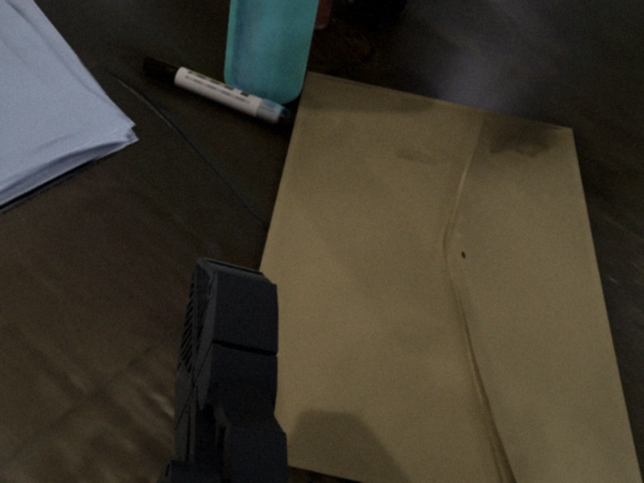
1. what depth is the spot at pixel [603, 430] at
[centimetres] Tell me briefly.
The depth is 44.1 centimetres.
2. For this image, determine the depth of the marker seen at [207, 89]. [centimetres] Tell me briefly.
About 58.3 centimetres.
3. camera to the spot at pixel [449, 128] distance pls
[centimetres] Tell me briefly.
Roughly 62.6 centimetres.
